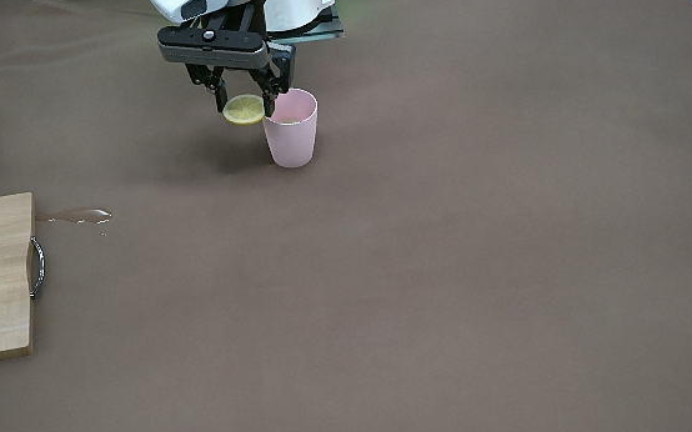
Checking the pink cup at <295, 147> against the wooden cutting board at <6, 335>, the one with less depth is the wooden cutting board.
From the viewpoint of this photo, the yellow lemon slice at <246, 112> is 121 cm away.
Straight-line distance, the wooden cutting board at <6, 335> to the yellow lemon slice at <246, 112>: 39 cm.
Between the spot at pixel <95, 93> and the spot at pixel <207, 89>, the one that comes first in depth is the spot at pixel <207, 89>.
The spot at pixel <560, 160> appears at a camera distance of 130 cm.
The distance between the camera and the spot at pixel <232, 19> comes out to 108 cm.
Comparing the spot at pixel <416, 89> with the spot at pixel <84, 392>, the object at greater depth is the spot at pixel <416, 89>.
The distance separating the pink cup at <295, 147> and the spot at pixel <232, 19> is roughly 23 cm.
